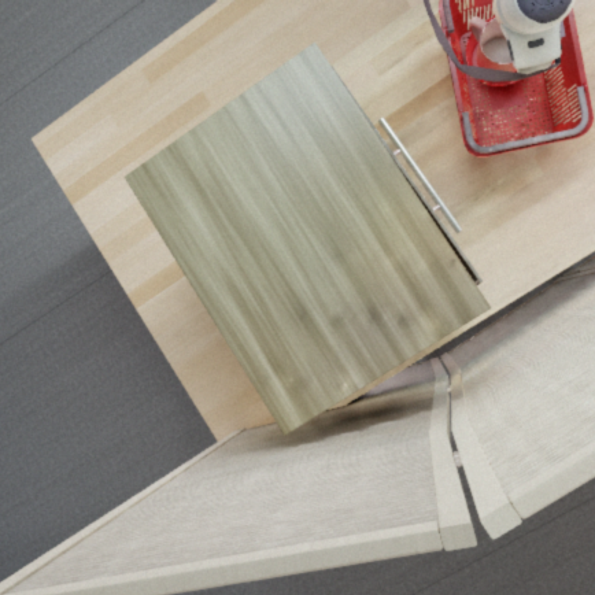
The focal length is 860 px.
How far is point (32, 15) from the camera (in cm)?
251.0
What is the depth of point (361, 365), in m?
1.088
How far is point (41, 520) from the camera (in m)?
2.530
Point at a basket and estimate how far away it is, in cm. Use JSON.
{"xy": [466, 95], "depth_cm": 147.5}
